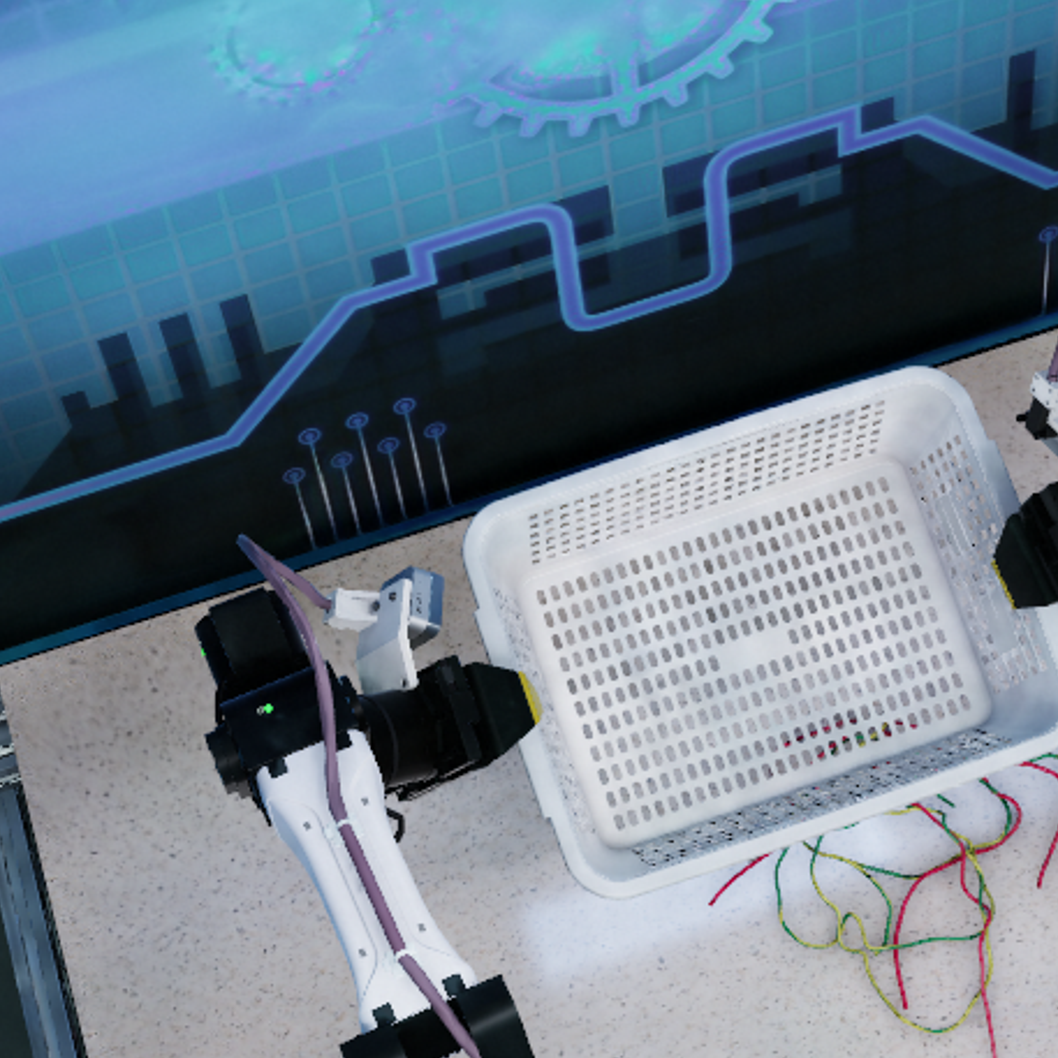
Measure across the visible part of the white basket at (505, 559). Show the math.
Physical size ~ 26.8 cm
Edge pixels: (706, 428), (839, 828)
Apparent size = sqrt((839 - 706)**2 + (828 - 428)**2) = 422 px
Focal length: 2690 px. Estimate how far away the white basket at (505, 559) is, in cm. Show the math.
Distance = focal length * physical size / apparent size = 2690 * 26.8 / 422 = 170.8 cm
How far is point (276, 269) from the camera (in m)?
1.838
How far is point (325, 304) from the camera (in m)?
1.881
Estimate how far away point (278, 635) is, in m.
1.561
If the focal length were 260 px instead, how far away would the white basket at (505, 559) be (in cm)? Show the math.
Distance = focal length * physical size / apparent size = 260 * 26.8 / 422 = 16.5 cm
